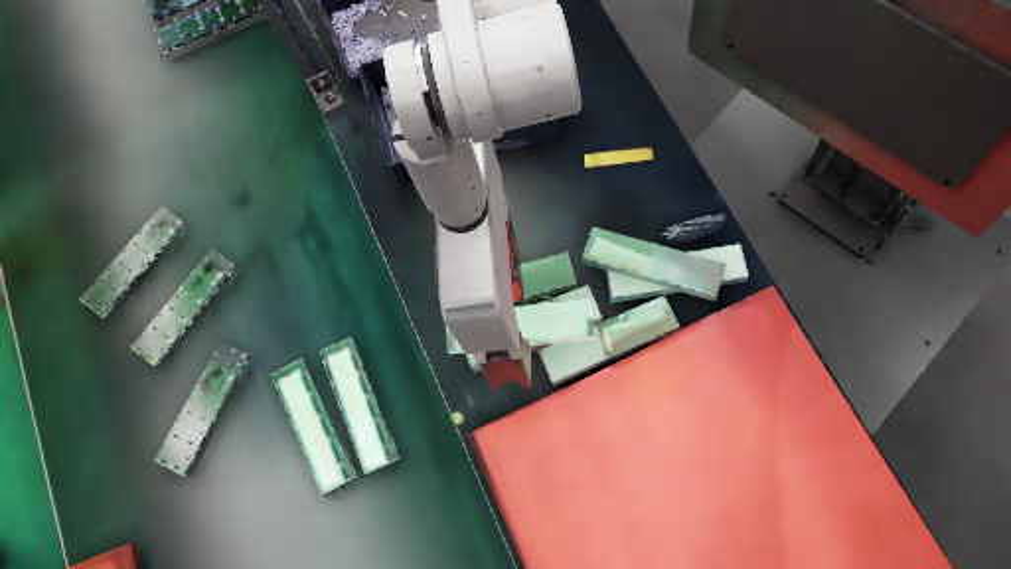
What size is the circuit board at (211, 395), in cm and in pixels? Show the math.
Physical span ~ 15.8 cm
Edge pixels: (171, 469), (237, 349)
Span in the image = sqrt((237 - 171)**2 + (469 - 349)**2) = 137 px
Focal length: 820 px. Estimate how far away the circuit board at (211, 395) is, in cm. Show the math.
Depth = focal length * physical span / span in the image = 820 * 15.8 / 137 = 94.6 cm
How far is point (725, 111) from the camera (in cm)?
144.9
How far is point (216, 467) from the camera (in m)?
0.982
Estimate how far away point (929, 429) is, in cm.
161.9
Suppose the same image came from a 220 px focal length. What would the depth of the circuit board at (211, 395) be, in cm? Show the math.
Depth = focal length * physical span / span in the image = 220 * 15.8 / 137 = 25.4 cm
